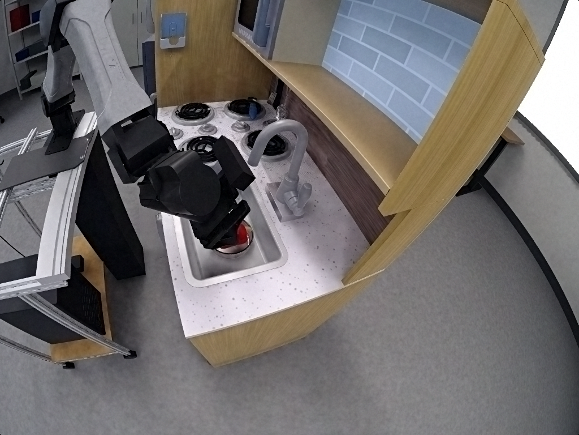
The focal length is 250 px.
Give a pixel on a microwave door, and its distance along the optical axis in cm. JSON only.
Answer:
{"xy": [255, 13], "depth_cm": 43.6}

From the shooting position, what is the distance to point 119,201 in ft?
2.350

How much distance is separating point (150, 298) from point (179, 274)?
0.685 m

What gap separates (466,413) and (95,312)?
1662 mm

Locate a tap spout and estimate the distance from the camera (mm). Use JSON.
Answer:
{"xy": [297, 128], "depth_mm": 365}

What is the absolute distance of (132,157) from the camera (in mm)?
243

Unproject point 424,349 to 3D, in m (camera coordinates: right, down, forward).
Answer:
(0.654, 0.640, 0.967)

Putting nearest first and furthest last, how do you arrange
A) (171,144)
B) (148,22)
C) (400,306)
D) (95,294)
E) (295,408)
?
(171,144) → (148,22) → (95,294) → (295,408) → (400,306)

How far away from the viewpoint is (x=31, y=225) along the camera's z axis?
1.908 feet

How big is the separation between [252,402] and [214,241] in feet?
2.366

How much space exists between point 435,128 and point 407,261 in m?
1.294

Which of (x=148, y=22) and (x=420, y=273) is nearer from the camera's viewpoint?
(x=148, y=22)

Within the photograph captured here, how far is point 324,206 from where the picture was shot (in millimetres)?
539

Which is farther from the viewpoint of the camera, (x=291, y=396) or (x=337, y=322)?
(x=337, y=322)

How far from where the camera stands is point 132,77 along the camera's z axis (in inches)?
8.86

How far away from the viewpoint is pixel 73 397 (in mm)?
511

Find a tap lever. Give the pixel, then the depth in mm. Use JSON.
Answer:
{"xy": [302, 192], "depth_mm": 419}

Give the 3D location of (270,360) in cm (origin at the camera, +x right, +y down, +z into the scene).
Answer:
(-7.2, 54.6, 84.3)

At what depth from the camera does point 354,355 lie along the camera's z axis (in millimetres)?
913

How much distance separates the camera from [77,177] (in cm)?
35.7
